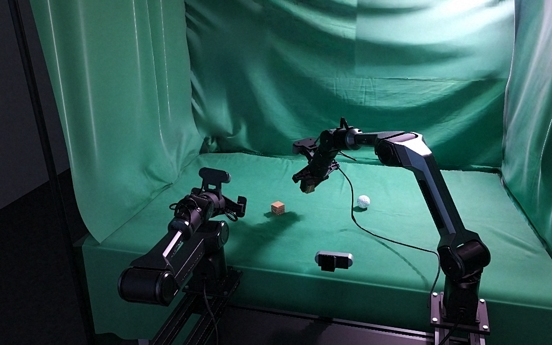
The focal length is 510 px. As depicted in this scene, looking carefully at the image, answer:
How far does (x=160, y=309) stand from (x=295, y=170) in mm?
707

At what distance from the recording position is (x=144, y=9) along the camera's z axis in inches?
65.03

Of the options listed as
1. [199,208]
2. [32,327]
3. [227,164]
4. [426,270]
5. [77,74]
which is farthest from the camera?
[32,327]

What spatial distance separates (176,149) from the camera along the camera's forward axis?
1.946 metres

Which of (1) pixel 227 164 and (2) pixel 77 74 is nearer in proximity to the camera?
(2) pixel 77 74

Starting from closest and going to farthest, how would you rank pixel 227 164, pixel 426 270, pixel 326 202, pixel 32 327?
pixel 426 270 → pixel 326 202 → pixel 227 164 → pixel 32 327

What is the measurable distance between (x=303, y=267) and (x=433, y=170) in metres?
0.422

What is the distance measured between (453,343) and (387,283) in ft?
0.666

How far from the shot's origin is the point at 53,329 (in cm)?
226.8

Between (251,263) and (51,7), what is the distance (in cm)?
82.9

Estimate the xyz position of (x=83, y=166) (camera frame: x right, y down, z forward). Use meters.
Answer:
(-0.544, -0.018, 1.446)

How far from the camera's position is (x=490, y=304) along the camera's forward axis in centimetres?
118.0

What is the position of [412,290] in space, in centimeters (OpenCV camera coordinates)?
(32.7, 28.3, 122.9)

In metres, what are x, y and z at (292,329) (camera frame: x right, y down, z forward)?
(0.038, 0.359, 1.171)

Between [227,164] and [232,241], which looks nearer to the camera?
[232,241]

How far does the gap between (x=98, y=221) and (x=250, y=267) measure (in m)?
0.486

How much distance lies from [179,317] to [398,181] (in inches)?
36.43

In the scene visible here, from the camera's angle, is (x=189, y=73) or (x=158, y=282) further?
(x=189, y=73)

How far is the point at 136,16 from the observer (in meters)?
1.633

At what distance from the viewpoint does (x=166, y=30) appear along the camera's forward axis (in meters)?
1.866

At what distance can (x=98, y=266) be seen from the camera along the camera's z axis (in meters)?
1.486

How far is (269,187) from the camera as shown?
1771 mm

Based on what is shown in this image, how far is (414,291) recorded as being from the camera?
4.023 feet
